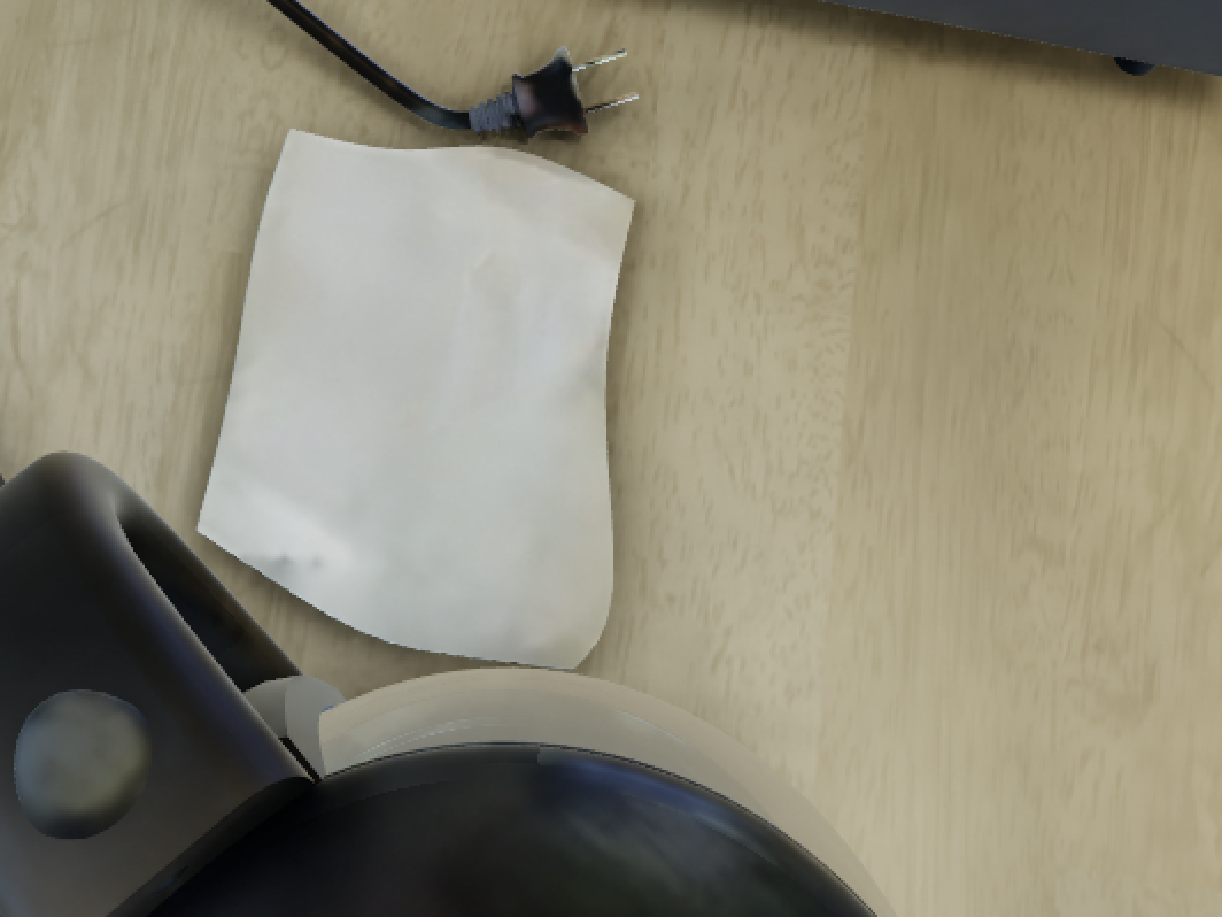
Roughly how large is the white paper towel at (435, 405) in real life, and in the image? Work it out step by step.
Real size ≈ 14.6 cm
Endpoints: (388, 640), (487, 147)
Apparent size = sqrt((487 - 388)^2 + (640 - 147)^2) = 503 px
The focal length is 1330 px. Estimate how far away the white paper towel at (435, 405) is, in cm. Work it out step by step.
Distance = focal length * real size / apparent size = 1330 * 14.6 / 503 = 38.6 cm
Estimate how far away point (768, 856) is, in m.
0.151
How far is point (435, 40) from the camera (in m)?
0.413
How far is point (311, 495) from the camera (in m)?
0.351
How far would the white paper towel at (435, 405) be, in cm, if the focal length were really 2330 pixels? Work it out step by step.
Distance = focal length * real size / apparent size = 2330 * 14.6 / 503 = 67.6 cm
